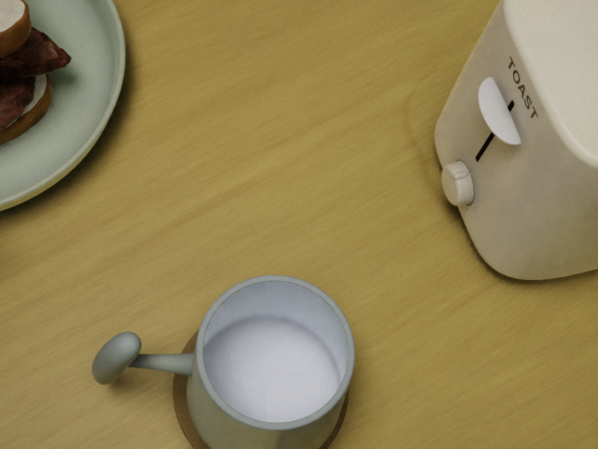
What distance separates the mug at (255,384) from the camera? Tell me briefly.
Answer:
Close to 0.541 metres.
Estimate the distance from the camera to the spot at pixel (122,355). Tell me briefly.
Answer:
I'd estimate 0.456 metres.
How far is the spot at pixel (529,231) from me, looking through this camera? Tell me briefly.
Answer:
Approximately 0.516 metres.
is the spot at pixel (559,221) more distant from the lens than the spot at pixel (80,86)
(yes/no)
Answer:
No
